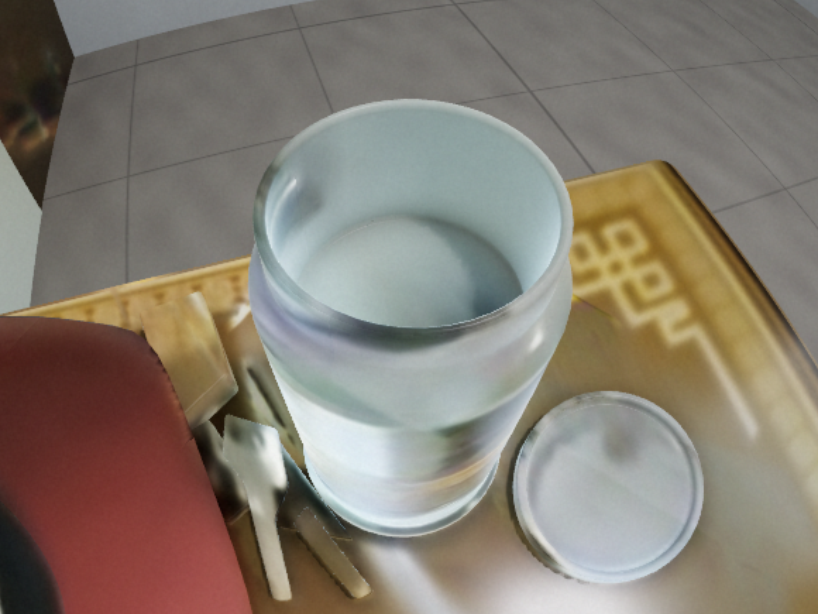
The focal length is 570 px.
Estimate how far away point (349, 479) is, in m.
0.17
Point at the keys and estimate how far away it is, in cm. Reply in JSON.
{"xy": [271, 483], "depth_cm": 22.9}
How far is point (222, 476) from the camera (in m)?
0.23
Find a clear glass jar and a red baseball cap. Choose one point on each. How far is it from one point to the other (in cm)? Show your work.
Clear glass jar: pixel (399, 239), depth ~ 17.5 cm
Red baseball cap: pixel (85, 517), depth ~ 17.9 cm
Offset in the image plane ~ 16.0 cm
Depth offset = 17.9 - 17.5 = 0.4 cm
Total distance = sqrt(offset in the image plane**2 + depth offset**2) = sqrt(16.0**2 + 0.4**2) = 16.0 cm
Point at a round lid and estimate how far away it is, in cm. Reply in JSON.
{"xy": [614, 517], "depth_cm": 21.6}
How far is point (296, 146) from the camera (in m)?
0.14
